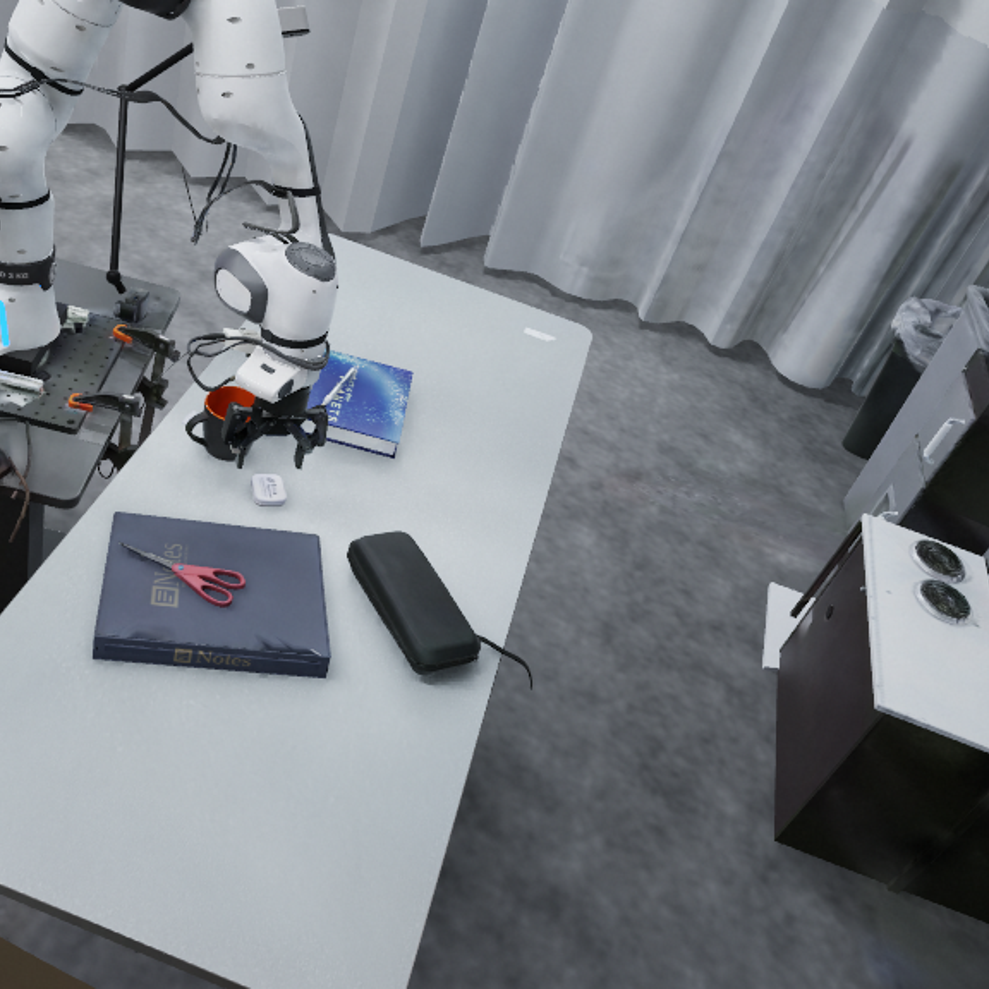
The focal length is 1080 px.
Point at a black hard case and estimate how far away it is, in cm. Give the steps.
Location: (431, 644)
Endpoints: (381, 621), (442, 582)
Apparent size = √((442 − 381)² + (621 − 582)²) = 72 px
True size ≈ 10.1 cm
Distance = focal length × true size ÷ apparent size = 1080 × 10.1 ÷ 72 = 151.5 cm
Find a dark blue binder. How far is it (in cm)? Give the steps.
Location: (146, 608)
Endpoints: (101, 585), (326, 603)
Apparent size = √((326 − 101)² + (603 − 585)²) = 226 px
True size ≈ 29.2 cm
Distance = focal length × true size ÷ apparent size = 1080 × 29.2 ÷ 226 = 139.5 cm
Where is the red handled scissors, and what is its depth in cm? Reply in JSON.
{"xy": [188, 572], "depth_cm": 142.4}
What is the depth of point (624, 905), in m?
2.11
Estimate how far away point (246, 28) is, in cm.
126.3
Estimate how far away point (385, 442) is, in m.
1.74
